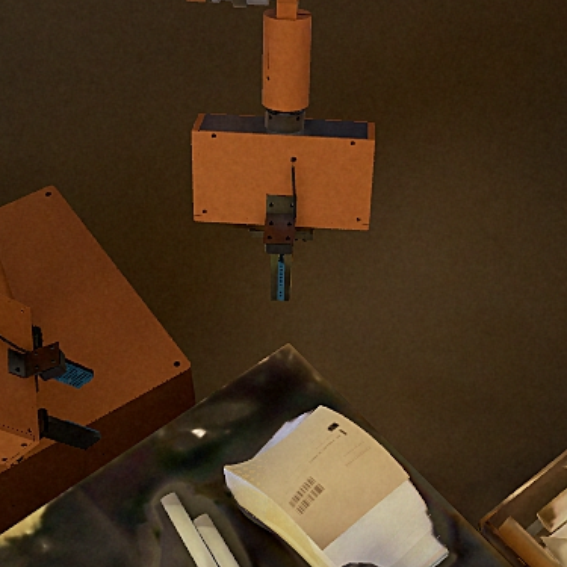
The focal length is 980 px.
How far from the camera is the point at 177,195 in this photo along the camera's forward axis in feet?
7.813

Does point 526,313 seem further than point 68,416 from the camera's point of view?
Yes

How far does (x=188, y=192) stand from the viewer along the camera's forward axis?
2.387 m

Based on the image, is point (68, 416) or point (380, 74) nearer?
point (68, 416)

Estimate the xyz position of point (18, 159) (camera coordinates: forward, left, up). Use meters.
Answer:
(2.470, 0.658, 0.309)

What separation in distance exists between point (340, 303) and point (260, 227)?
4.215 feet

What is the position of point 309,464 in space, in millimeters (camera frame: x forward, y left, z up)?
(978, -26, -179)

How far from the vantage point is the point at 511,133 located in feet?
8.236

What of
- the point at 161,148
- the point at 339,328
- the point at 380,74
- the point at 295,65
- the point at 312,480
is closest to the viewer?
the point at 295,65

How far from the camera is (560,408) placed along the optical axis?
1.978 m

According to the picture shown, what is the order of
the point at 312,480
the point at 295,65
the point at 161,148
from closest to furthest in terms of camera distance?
1. the point at 295,65
2. the point at 312,480
3. the point at 161,148

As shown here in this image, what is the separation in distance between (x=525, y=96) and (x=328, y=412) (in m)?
1.804

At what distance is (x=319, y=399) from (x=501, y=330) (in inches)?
42.99

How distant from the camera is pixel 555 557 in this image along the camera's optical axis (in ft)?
3.262

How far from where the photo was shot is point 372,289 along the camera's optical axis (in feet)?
7.169

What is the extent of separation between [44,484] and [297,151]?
1075 millimetres

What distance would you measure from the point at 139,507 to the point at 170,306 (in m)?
1.158

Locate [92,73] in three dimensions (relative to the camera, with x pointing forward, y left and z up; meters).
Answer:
(2.686, 0.518, 0.573)

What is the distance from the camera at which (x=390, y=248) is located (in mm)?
2262

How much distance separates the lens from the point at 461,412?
77.87 inches

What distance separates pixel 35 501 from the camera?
5.702 feet

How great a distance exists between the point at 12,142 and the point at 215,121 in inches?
69.89
